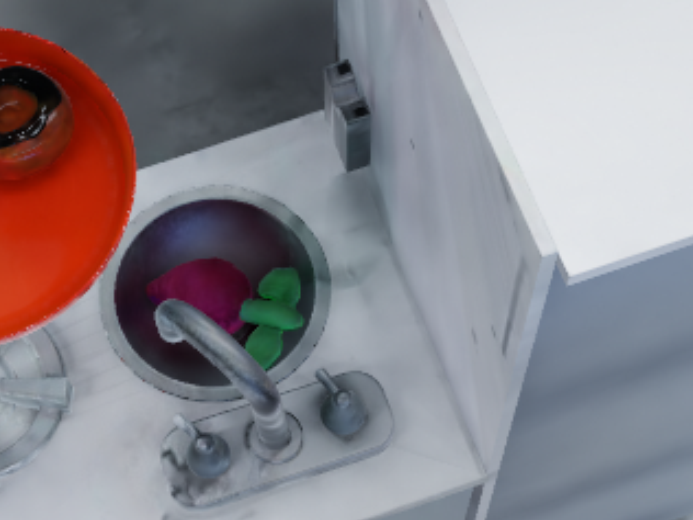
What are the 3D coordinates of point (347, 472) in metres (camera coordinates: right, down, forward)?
(0.001, 0.143, 1.175)

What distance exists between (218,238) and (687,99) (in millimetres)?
488

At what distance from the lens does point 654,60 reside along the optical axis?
87.3cm

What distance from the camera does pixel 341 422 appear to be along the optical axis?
1.15 m

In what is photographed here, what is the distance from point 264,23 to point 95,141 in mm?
952

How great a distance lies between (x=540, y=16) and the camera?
88.3cm

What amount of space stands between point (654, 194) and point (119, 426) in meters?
0.48

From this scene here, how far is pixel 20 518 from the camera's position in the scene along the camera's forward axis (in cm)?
116.2

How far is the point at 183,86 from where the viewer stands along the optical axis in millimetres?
1799

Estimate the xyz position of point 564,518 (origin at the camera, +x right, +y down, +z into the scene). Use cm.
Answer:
(17.1, 20.4, 139.2)

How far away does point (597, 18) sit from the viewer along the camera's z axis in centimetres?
88.2

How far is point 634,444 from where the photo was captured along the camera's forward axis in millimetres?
1246

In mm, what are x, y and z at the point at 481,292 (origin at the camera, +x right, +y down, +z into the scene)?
(75, 19, 992)

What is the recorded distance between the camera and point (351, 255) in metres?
1.24

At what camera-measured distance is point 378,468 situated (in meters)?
1.18

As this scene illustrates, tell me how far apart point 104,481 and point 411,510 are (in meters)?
0.21
